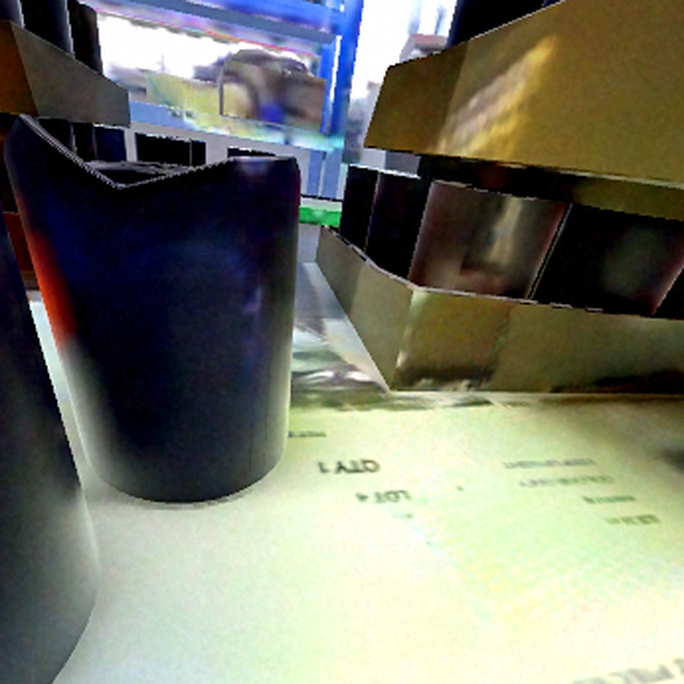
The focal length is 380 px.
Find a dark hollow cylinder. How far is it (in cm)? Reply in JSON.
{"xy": [198, 277], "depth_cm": 10.8}
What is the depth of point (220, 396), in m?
0.131
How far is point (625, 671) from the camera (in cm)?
12.2
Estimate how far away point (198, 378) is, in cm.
12.4
